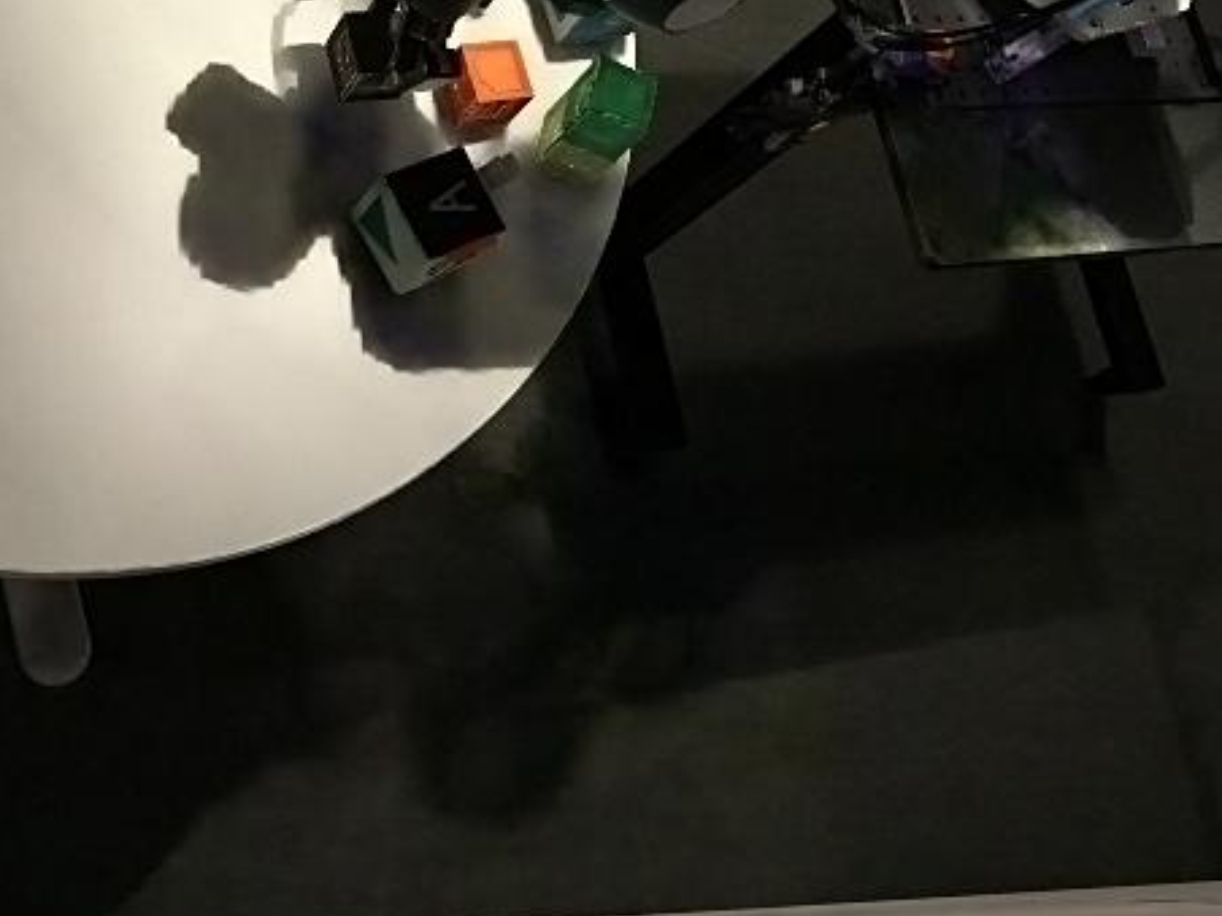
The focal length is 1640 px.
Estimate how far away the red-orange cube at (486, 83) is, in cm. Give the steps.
Physical size ≈ 7.0 cm
Edges: (481, 40), (492, 123)
Size in the image = √((492 - 481)² + (123 - 40)²) = 84 px
Distance = focal length · physical size / size in the image = 1640 · 7.0 / 84 = 136.7 cm
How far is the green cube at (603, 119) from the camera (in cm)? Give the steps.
Physical size ≈ 7.4 cm
Edges: (590, 151), (627, 67)
Size in the image = √((627 - 590)² + (151 - 67)²) = 92 px
Distance = focal length · physical size / size in the image = 1640 · 7.4 / 92 = 131.9 cm
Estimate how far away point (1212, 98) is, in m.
1.629
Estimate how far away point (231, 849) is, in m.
1.832
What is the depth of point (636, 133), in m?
1.311
